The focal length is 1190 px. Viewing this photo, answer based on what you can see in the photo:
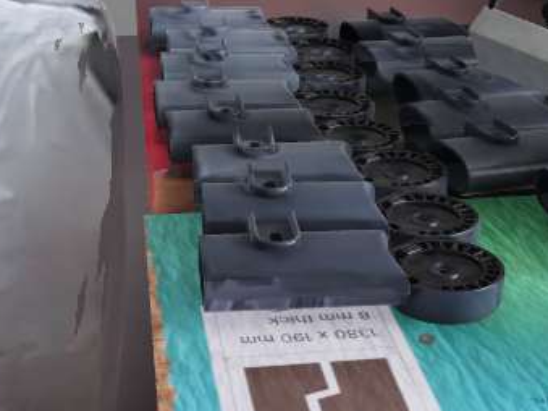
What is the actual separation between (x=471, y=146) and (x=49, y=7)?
0.52 metres

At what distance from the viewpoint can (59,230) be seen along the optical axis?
1122 mm

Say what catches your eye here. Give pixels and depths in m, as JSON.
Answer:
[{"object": "dark grey housing tube", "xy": [261, 280], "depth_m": 0.595}]

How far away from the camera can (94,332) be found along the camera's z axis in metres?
1.18

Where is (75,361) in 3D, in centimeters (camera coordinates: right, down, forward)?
(-19.3, 15.2, 116.7)

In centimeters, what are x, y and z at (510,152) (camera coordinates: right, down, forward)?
(15.1, -3.4, 75.7)

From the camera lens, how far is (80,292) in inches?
45.27

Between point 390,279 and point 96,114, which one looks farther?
point 96,114

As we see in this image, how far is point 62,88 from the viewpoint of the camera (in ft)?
3.64

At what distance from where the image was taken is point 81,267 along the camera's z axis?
3.758 ft

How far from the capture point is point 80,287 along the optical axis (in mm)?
1149

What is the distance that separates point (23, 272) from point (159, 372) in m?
0.57

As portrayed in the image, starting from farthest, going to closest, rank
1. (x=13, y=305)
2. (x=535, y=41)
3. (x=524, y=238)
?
(x=13, y=305), (x=524, y=238), (x=535, y=41)

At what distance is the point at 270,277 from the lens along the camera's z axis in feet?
1.96

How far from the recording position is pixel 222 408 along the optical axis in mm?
540

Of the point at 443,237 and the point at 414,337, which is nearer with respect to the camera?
the point at 414,337

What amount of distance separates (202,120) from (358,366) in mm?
276

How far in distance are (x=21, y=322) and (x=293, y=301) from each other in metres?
0.58
